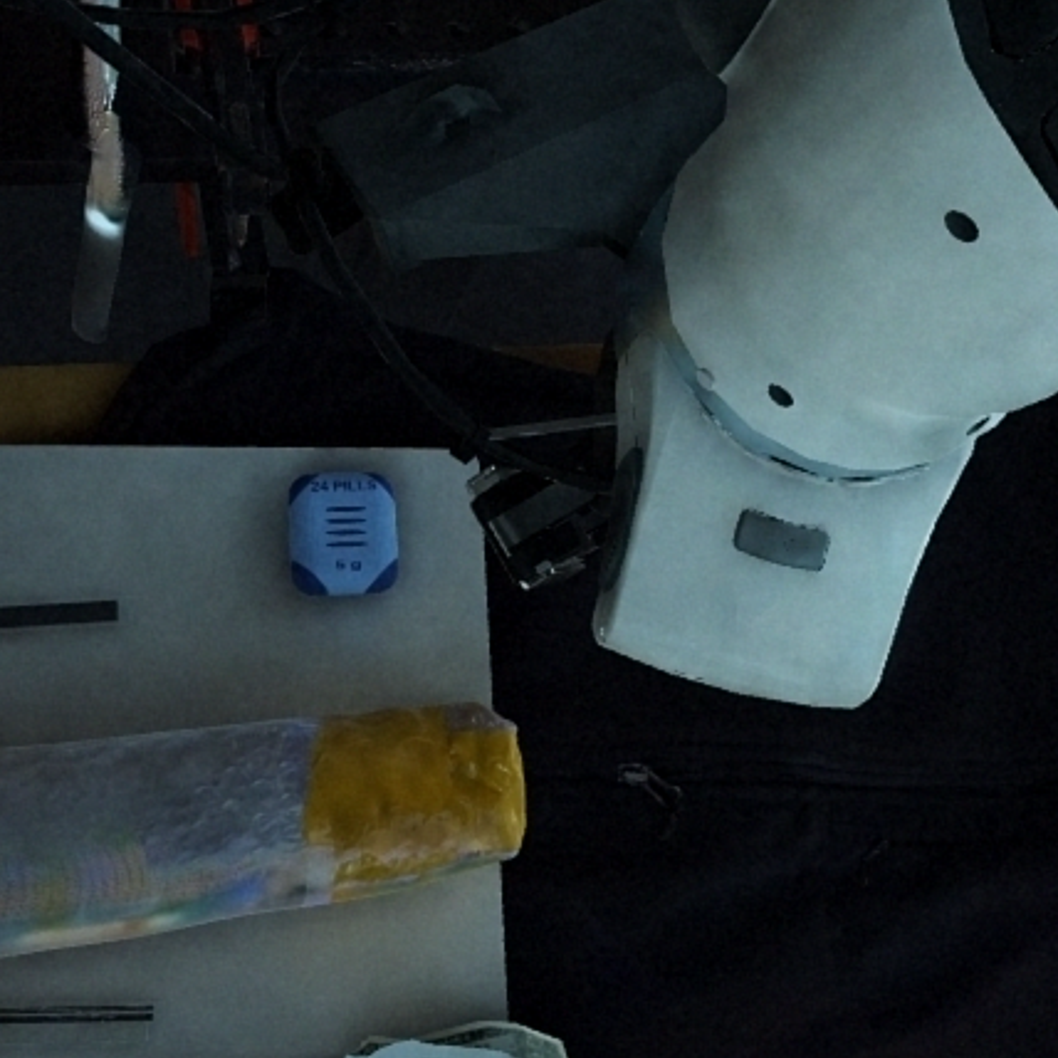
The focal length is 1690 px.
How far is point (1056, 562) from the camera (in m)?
0.830
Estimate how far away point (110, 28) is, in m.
0.629
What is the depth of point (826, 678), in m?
0.368
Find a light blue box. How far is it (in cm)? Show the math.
Location: (357, 545)
Edge pixels: (343, 472), (343, 595)
Size in the image = 595 − 472 = 123 px
Real size ≈ 5.1 cm
Distance = focal length × real size / size in the image = 1690 × 5.1 / 123 = 70.1 cm
